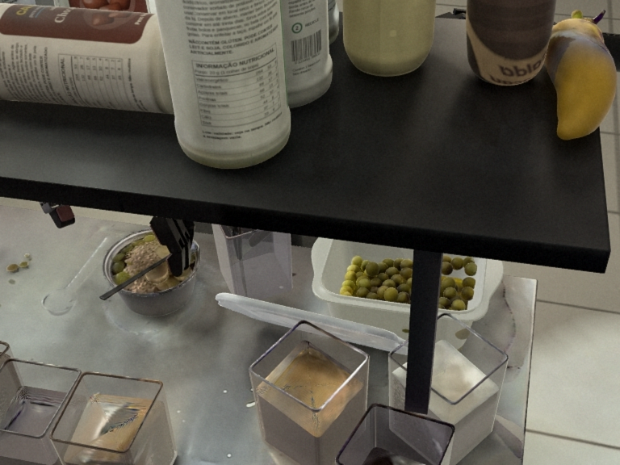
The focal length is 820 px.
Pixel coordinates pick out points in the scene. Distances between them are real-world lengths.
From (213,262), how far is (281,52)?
0.72 metres

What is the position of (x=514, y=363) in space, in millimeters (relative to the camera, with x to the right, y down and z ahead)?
(264, 169, 1059)

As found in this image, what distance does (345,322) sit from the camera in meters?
0.92

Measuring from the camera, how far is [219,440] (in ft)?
3.25

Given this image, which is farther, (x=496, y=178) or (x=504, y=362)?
(x=504, y=362)

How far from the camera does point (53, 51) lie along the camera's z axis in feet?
1.91

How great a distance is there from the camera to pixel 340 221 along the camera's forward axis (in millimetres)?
523

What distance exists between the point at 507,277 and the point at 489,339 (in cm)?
12.4

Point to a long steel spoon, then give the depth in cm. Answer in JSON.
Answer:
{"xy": [125, 284], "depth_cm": 107.5}

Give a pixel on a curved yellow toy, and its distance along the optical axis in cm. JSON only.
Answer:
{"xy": [570, 52], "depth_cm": 59.1}

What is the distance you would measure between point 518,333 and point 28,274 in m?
0.71

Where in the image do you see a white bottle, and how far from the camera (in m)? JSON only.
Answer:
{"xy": [240, 119], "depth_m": 0.534}

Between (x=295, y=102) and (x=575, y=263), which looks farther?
(x=295, y=102)

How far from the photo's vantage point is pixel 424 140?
0.58m

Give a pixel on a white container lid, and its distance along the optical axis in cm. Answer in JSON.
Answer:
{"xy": [377, 334], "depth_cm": 90.5}

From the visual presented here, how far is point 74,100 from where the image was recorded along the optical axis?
605mm

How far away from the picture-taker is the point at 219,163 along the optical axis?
1.825 feet

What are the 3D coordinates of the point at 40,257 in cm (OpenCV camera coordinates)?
(-41.0, 3.7, 125.0)

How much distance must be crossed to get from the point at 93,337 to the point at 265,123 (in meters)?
0.67

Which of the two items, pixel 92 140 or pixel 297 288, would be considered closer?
pixel 92 140

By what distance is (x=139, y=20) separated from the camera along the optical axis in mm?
582
